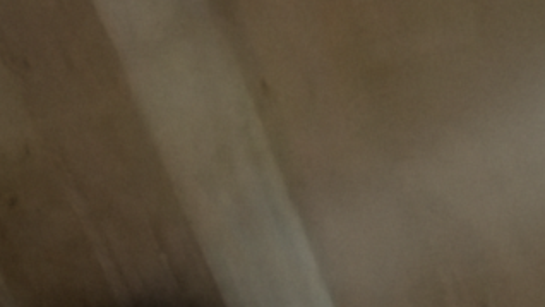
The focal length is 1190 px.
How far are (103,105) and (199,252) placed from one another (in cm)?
4.5

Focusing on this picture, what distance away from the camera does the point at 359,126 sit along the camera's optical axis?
0.942 feet

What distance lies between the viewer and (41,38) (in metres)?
0.282

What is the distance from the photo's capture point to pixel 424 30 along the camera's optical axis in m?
0.278

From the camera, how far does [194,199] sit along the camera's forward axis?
0.296m

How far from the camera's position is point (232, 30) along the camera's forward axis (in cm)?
27.9

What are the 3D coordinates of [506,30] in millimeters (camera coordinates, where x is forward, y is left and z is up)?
(277, -52, 27)

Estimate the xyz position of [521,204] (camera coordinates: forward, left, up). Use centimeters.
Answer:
(29.3, -5.9, -1.2)

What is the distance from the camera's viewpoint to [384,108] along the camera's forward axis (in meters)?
0.285

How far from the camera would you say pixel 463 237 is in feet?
0.973

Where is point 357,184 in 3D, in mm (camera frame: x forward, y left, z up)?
(293, -20, -8)

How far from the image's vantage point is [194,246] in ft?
0.986

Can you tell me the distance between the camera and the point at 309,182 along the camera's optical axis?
293 millimetres
